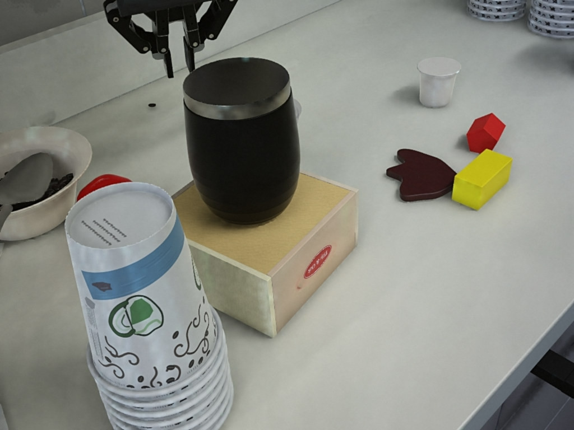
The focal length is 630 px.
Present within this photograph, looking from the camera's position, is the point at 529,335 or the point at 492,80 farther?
the point at 492,80

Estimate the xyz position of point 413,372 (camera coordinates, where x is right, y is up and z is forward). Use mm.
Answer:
(92, -114, 456)

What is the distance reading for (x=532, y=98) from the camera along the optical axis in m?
0.757

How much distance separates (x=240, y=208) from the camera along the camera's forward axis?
0.474m

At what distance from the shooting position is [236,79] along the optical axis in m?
0.495

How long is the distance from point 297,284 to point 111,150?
332 mm

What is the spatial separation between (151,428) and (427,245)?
0.940 feet

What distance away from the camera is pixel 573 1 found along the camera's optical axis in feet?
2.789

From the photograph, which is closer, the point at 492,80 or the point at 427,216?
the point at 427,216

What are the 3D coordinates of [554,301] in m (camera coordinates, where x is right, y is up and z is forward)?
(0.213, -0.069, 0.502)

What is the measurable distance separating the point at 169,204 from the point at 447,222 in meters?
0.314

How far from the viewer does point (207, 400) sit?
40.5cm

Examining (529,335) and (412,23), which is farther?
(412,23)

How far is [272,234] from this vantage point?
489 millimetres

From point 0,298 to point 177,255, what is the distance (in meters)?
0.272

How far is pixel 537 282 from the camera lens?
0.519m

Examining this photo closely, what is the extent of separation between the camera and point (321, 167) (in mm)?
667

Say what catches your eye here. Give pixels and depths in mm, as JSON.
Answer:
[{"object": "scoop", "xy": [36, 166], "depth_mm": 631}, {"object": "black cup", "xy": [220, 136], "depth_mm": 438}, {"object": "yellow block", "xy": [481, 185], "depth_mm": 579}, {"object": "white small cup", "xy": [441, 87], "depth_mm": 730}]
